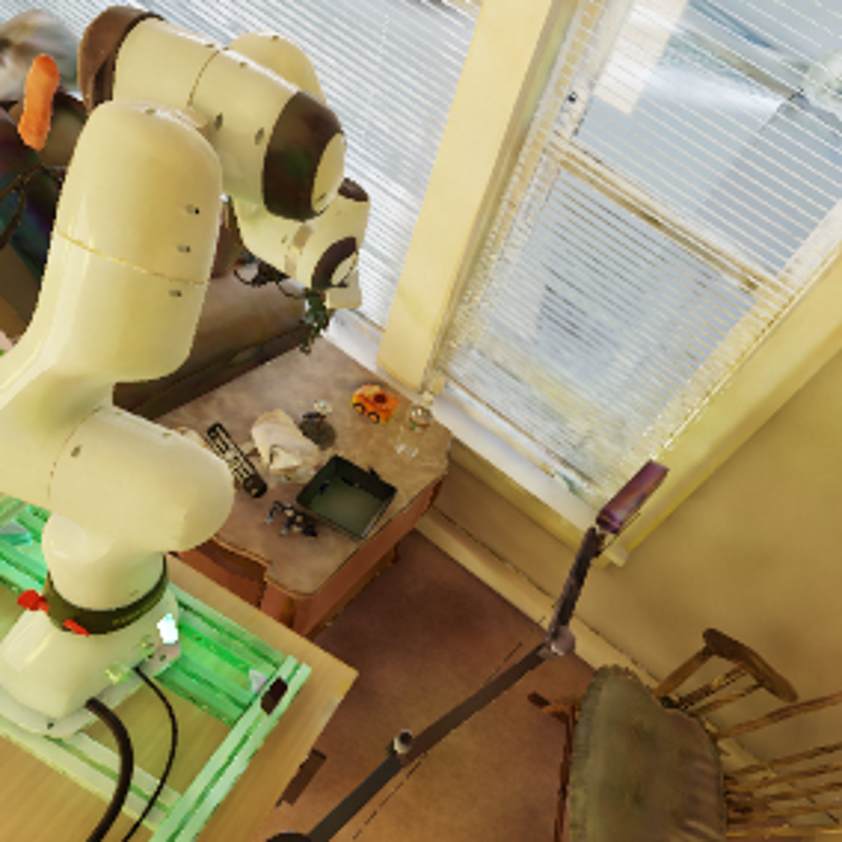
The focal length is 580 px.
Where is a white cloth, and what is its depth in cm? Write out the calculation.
Location: (303, 461)
Edge pixels: (252, 433), (314, 474)
Size in the image = sqrt((314 - 252)^2 + (474 - 433)^2) = 74 px
Physical size: about 16.0 cm
Distance from the camera = focal length * physical size / size in the image = 580 * 16.0 / 74 = 125.4 cm
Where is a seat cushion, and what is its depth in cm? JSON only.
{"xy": [621, 760], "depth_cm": 132.9}
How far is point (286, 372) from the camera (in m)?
1.53
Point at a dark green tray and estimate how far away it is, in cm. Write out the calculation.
Location: (366, 499)
Edge pixels: (311, 478), (379, 516)
Size in the image = sqrt((379 - 311)^2 + (516 - 478)^2) = 78 px
Physical size: about 17.4 cm
Distance from the camera = focal length * physical size / size in the image = 580 * 17.4 / 78 = 129.4 cm
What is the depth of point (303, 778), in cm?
82.0
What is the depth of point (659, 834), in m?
1.26
